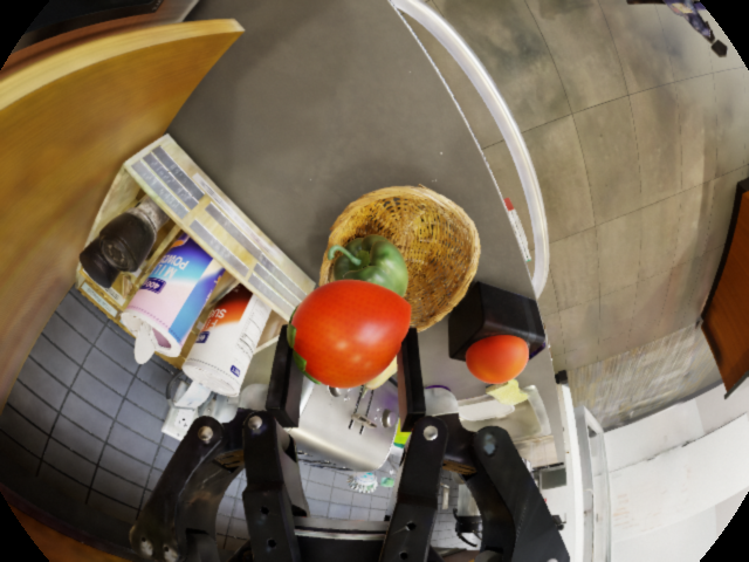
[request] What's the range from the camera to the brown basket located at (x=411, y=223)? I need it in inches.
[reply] 12.8 inches
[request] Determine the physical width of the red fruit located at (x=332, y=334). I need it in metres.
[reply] 0.041 metres
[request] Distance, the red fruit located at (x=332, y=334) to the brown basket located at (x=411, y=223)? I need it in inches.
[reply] 9.8 inches
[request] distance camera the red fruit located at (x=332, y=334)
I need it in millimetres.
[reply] 96 millimetres
